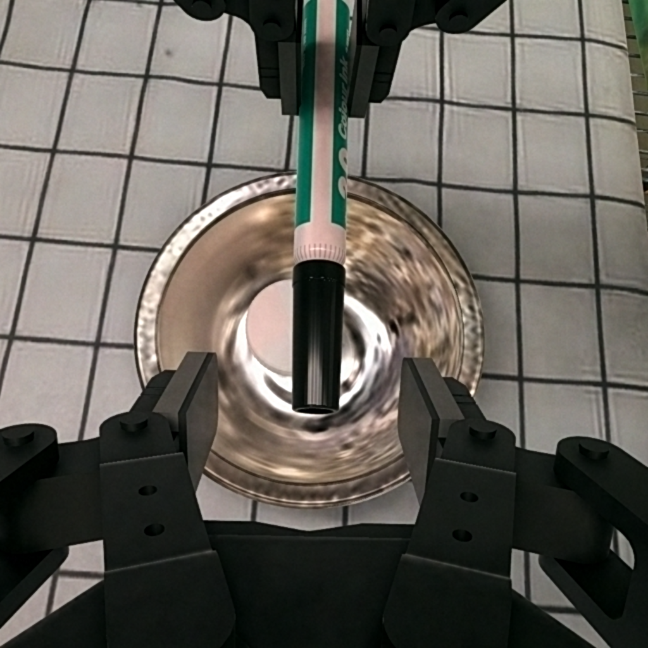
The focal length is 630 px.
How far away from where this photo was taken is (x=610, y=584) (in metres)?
0.106

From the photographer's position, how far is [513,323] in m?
0.293

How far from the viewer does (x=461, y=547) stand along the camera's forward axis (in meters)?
0.076

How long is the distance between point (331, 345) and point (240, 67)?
211mm

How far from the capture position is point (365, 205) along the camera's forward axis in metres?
0.261

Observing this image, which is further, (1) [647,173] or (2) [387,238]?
(1) [647,173]

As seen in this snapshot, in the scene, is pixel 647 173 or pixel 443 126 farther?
pixel 647 173

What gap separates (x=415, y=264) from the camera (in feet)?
0.873

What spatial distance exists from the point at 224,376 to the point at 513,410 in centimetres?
12.9

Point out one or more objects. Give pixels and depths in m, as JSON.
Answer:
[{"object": "black marker cap", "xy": [313, 337], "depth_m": 0.178}]

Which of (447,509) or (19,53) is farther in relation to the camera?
(19,53)

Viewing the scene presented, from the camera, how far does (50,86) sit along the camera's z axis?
1.050 feet

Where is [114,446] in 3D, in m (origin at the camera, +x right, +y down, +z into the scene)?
(-0.035, 0.021, 0.106)

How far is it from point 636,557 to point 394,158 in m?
0.252

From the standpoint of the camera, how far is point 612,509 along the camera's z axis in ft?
0.318

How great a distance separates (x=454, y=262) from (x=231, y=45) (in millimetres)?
180

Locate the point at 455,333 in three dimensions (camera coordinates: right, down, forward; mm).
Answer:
(52, 4, 249)

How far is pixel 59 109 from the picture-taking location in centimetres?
31.6
